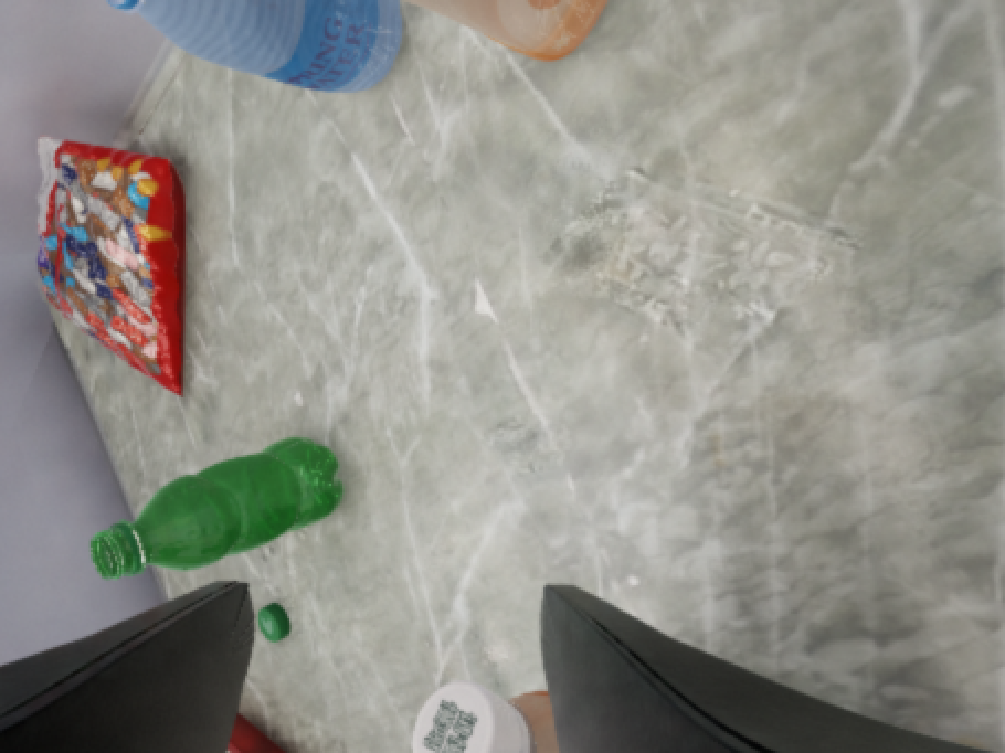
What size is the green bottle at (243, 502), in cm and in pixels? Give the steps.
Real span ≈ 15.4 cm
Edge pixels: (91, 558), (339, 468)
Apparent span = √((339 - 91)² + (558 - 468)²) = 264 px
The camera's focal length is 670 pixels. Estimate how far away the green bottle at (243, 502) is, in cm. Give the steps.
Distance = focal length × real span / apparent span = 670 × 15.4 / 264 = 39.1 cm
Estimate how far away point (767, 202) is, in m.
0.26
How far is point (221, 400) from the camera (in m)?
0.54
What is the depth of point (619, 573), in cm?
33.7
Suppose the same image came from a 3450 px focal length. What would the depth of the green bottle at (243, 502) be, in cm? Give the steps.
Distance = focal length × real span / apparent span = 3450 × 15.4 / 264 = 201.2 cm
